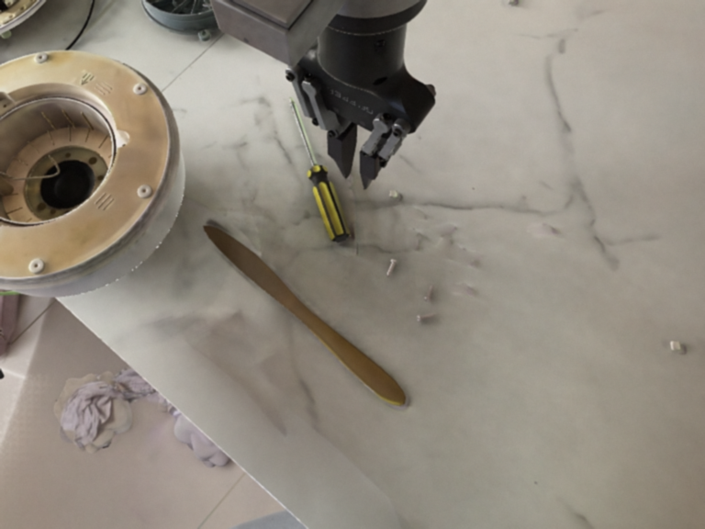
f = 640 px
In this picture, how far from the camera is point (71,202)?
49.5 cm
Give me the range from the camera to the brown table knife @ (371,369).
48.7 cm
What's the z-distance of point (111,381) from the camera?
139.7 cm
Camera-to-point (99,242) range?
42.9 cm
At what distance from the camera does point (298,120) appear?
55.9 cm
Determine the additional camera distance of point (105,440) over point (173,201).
88.0 cm
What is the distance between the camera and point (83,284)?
45.1 cm
